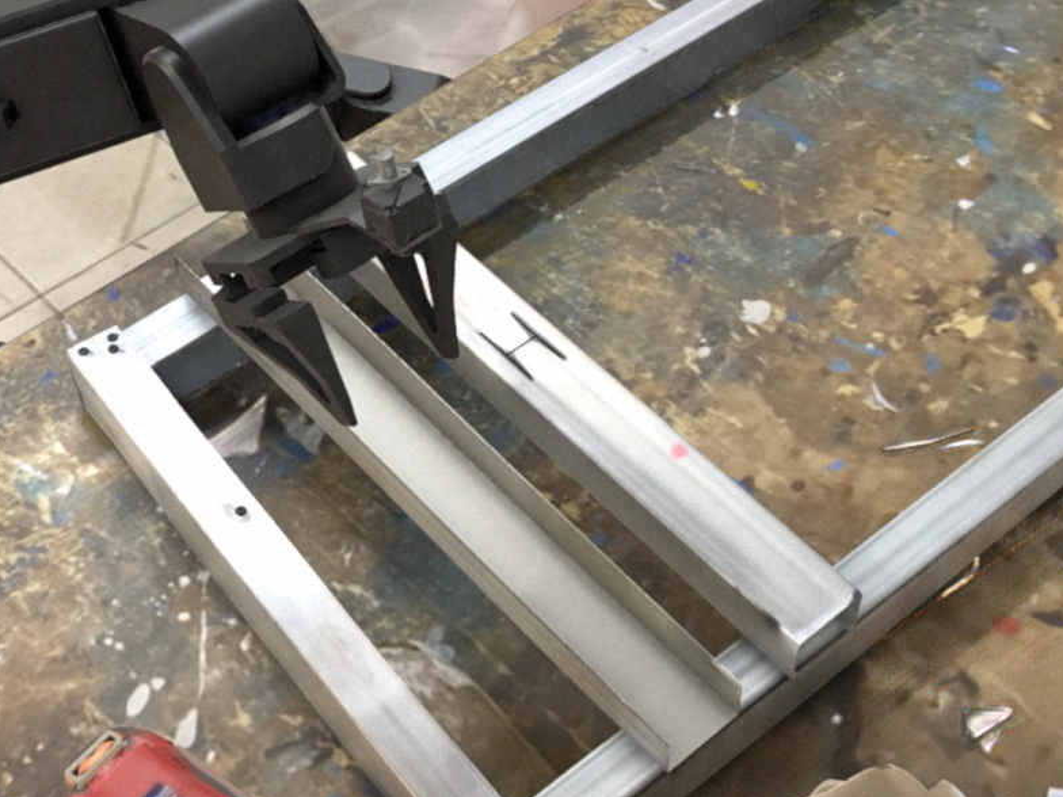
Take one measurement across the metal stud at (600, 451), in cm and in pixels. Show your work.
Real span: about 6.0 cm
Opposite edges: (574, 479), (644, 404)
Span in pixels = sqrt((644 - 574)^2 + (479 - 404)^2) = 103 px
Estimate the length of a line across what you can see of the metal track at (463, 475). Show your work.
Real span: about 6.1 cm
Opposite edges: (417, 524), (491, 447)
Span in pixels = sqrt((491 - 417)^2 + (524 - 447)^2) = 107 px
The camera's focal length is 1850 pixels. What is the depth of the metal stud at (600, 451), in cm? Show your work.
Distance from the camera = focal length * real span / span in pixels = 1850 * 6.0 / 103 = 107.8 cm
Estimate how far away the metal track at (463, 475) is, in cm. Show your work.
Distance from the camera = focal length * real span / span in pixels = 1850 * 6.1 / 107 = 105.5 cm
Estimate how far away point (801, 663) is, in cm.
102.2
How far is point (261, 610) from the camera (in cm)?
103.6
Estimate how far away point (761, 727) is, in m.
1.04
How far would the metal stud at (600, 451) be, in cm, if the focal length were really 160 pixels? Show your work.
Distance from the camera = focal length * real span / span in pixels = 160 * 6.0 / 103 = 9.3 cm
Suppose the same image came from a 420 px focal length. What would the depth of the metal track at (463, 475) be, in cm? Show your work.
Distance from the camera = focal length * real span / span in pixels = 420 * 6.1 / 107 = 23.9 cm
